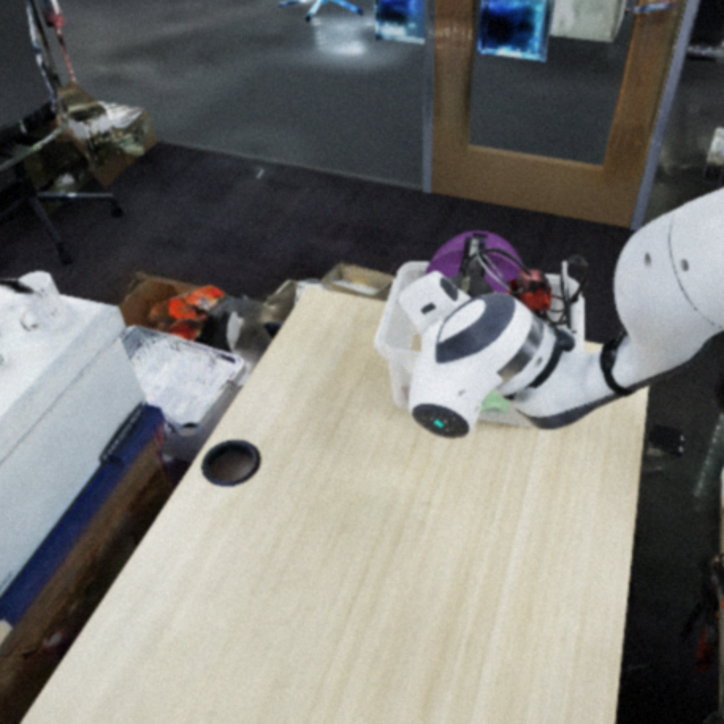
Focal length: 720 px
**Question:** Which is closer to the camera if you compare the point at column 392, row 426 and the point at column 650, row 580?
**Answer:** the point at column 392, row 426

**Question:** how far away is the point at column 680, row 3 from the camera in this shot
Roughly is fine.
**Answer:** 8 ft

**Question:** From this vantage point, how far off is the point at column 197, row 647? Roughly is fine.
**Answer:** 3 ft

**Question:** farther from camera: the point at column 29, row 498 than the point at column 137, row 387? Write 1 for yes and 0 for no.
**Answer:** 0

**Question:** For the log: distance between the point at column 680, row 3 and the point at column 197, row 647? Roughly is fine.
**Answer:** 8 ft

